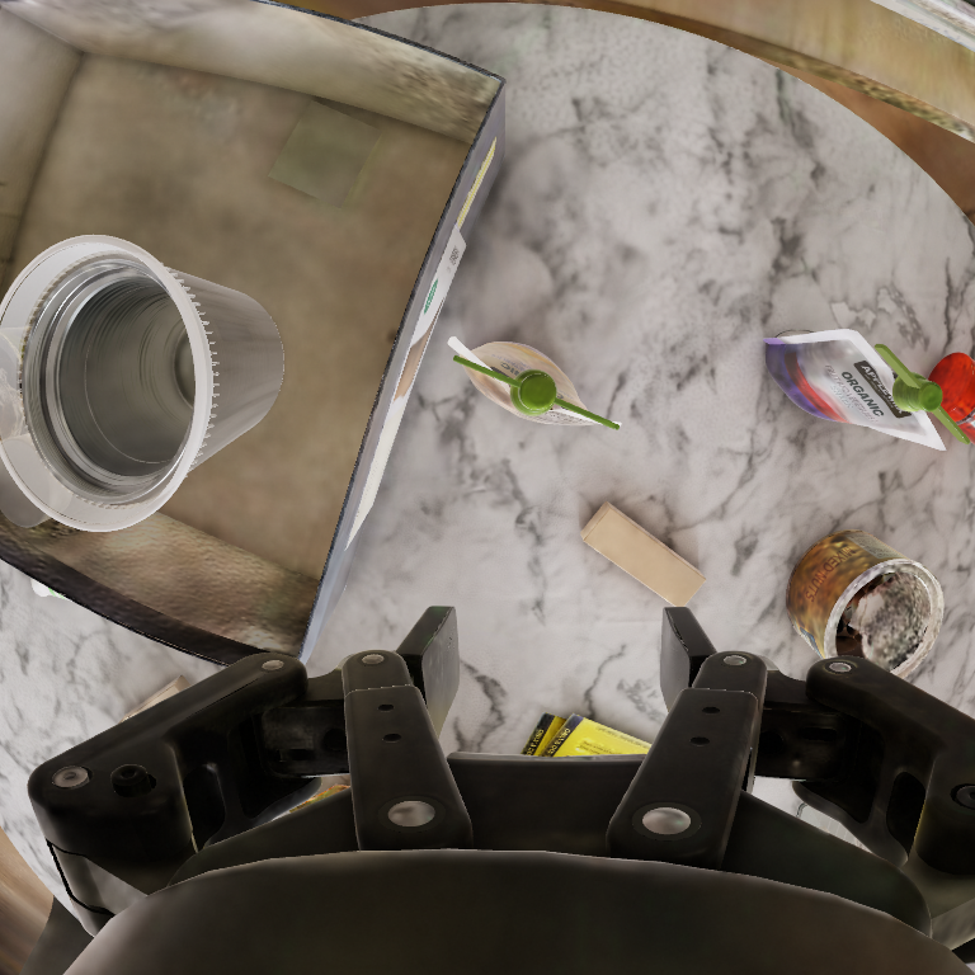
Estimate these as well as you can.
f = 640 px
The Euclidean distance from the gripper fingertips to the open can at 884,596 is 30.6 cm.
The lateral offset of the clear cup at 225,372 from the gripper fingertips is 13.7 cm to the left.
Comparing the packet at 827,377 with the note at 329,151, the fingertips are nearer to the packet.
